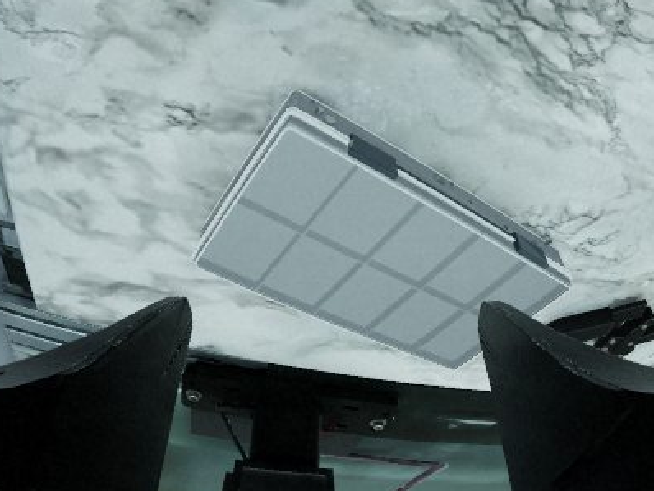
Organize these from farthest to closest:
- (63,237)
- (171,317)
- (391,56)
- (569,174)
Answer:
(63,237)
(569,174)
(391,56)
(171,317)

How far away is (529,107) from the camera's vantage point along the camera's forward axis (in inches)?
9.90

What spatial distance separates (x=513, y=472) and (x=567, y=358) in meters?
0.045

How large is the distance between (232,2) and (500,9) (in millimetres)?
128

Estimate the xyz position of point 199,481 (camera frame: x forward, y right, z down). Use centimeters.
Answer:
(69.3, -19.3, 35.8)

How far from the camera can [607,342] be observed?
384mm

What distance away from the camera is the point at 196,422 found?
500mm

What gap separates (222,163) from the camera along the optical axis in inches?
11.22

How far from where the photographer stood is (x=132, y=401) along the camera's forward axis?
0.361 ft

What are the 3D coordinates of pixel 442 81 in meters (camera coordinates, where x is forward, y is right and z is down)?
(0.244, 0.059, -0.084)

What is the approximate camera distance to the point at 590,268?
0.340 metres

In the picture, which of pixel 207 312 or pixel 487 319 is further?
pixel 207 312

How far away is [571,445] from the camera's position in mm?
84

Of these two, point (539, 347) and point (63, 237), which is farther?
point (63, 237)

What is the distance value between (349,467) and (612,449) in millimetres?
600

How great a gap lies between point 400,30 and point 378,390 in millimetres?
333

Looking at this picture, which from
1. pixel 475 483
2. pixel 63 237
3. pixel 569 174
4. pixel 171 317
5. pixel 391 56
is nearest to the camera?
pixel 171 317

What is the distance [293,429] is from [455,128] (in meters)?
0.281

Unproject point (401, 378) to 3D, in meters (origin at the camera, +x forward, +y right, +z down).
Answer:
(0.445, 0.067, 0.121)

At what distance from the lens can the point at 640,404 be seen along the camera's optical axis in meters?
0.064

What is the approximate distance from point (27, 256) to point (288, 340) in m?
0.221

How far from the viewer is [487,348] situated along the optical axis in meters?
0.142

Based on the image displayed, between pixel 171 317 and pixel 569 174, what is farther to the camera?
pixel 569 174
